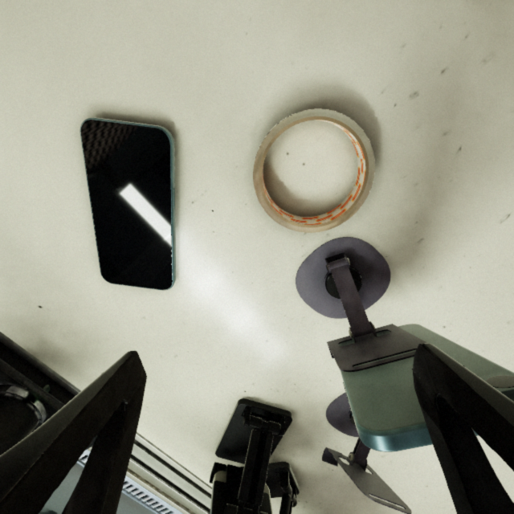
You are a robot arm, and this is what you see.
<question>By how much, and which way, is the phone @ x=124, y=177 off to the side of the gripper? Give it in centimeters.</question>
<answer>left by 11.7 cm</answer>
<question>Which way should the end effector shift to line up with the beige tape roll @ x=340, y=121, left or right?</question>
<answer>right</answer>
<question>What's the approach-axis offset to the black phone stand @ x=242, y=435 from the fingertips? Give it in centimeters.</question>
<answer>12.0 cm</answer>
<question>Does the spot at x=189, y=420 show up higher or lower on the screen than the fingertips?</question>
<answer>lower</answer>
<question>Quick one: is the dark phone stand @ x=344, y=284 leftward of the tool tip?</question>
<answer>no</answer>
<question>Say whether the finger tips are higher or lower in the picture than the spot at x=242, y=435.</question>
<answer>higher</answer>
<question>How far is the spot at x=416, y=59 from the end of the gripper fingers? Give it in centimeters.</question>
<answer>22.5 cm</answer>
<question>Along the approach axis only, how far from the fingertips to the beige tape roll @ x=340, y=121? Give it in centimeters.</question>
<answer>15.5 cm</answer>
